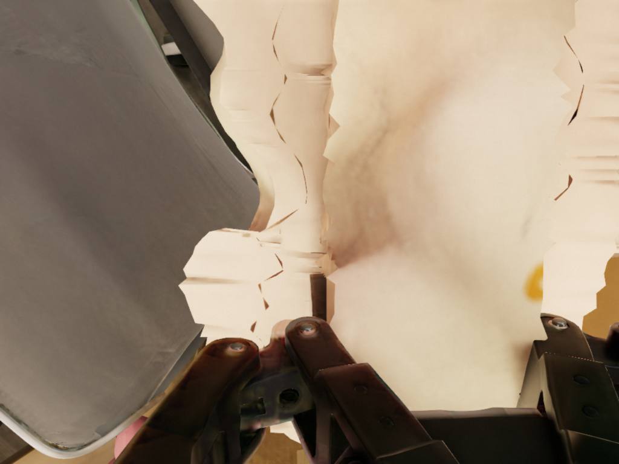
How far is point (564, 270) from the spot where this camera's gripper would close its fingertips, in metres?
0.068

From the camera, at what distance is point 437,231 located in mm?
117

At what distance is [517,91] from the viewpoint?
4.20 inches

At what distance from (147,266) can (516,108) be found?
1.189 feet

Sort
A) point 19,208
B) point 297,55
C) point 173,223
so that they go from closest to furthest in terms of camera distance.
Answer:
1. point 297,55
2. point 19,208
3. point 173,223

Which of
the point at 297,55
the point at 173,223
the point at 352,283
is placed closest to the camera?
the point at 352,283

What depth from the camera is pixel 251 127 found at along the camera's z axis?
0.529 feet

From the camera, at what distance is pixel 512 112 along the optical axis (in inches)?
4.17

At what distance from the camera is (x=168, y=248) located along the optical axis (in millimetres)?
437

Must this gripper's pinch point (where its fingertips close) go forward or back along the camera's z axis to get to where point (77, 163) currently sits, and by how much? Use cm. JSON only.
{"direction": "forward", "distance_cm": 22.2}

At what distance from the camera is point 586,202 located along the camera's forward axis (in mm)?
173

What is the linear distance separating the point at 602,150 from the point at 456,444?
12.8 cm

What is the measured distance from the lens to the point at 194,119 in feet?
1.828

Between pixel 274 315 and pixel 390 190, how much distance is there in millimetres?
78

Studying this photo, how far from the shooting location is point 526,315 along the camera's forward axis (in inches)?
4.47

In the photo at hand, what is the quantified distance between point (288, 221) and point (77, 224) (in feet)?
0.902

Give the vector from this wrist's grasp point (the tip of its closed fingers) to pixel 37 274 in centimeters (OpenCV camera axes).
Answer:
(-23.3, 0.9, 18.2)

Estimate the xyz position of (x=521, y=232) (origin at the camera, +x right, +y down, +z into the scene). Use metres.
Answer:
(0.050, 0.000, 0.111)

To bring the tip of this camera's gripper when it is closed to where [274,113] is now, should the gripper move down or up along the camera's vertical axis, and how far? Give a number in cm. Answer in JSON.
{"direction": "up", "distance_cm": 6.2}

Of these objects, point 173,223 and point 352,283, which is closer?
point 352,283

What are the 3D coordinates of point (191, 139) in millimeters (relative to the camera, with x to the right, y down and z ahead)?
(-130, -102, 527)

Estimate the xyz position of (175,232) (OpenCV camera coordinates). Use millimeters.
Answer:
(-127, 0, 451)

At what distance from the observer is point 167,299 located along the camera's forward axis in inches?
16.38

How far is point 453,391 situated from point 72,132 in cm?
38.5

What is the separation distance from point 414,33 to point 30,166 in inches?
13.61

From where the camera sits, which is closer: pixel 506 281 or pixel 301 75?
pixel 506 281

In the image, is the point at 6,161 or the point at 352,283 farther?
the point at 6,161
